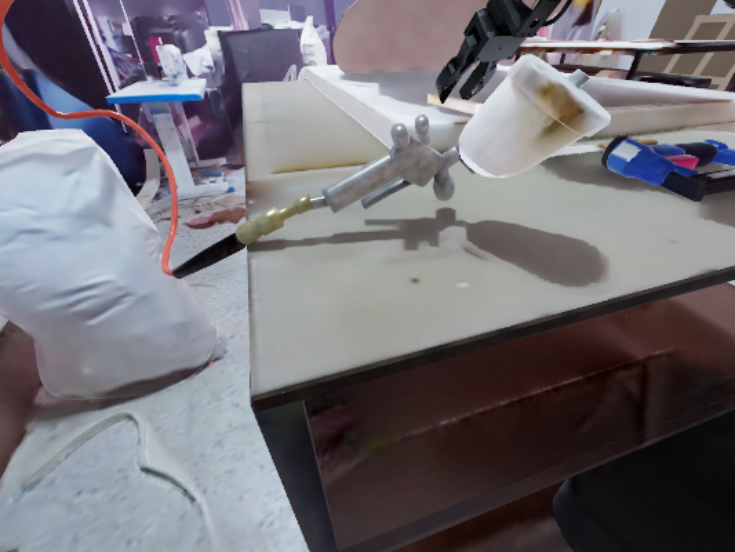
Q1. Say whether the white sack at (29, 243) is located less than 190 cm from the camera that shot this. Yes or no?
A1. Yes

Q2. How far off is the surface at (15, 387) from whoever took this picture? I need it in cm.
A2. Approx. 121.3 cm

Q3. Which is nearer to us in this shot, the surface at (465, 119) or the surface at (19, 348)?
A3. The surface at (465, 119)

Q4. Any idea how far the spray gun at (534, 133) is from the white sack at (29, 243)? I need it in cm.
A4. Approx. 121.9 cm

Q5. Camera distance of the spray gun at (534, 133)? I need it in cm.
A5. Approx. 26.5 cm

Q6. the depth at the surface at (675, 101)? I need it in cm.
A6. Approx. 71.0 cm

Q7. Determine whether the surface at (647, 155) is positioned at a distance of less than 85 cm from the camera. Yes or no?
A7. Yes

